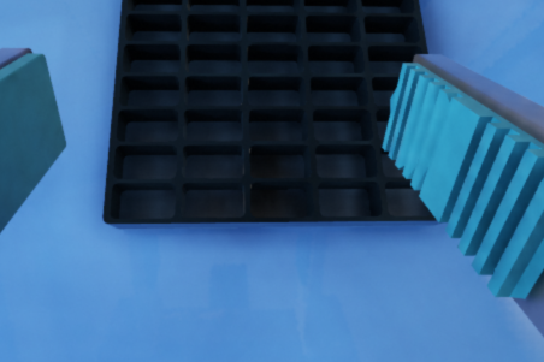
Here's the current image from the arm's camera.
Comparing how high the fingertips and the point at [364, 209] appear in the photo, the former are higher.
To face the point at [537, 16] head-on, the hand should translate 5.0 in to the right and 0.2 in up.
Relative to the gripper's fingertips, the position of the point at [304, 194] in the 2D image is lower.
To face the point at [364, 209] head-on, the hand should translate 1.8 in to the right and 1.8 in down.
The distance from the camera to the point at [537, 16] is 6.1 in.
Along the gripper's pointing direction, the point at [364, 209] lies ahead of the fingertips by 0.7 in.
